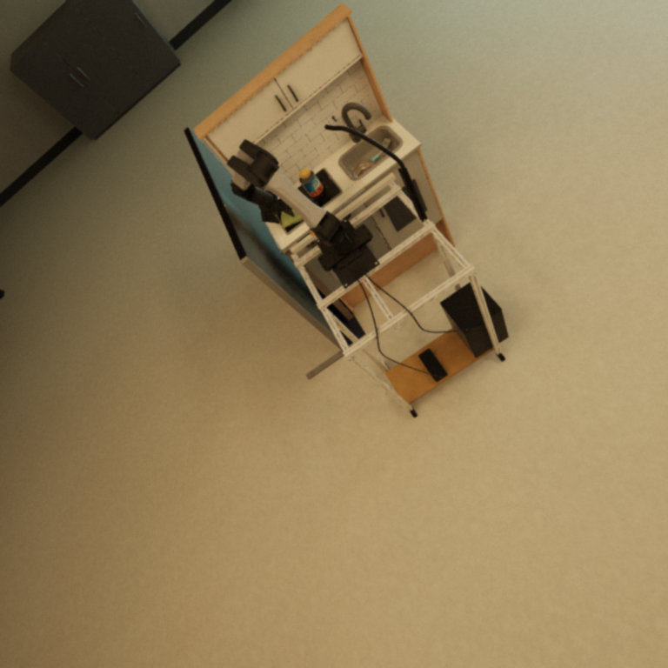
the cupboard door at (346, 50) depth (from camera): 1.44 meters
the cupboard door at (346, 50)–the spot at (478, 63) distance: 1.57 meters
the spot at (180, 524) camera range: 2.19 meters
lens-to-spot at (398, 359) distance: 2.02 meters
range the spot at (398, 359) to the spot at (223, 343): 1.13 meters
camera-to-spot at (547, 310) distance: 1.81 meters
less depth (the spot at (463, 70) vs the spot at (282, 430)): the spot at (282, 430)
the spot at (223, 343) observed depth: 2.58 meters
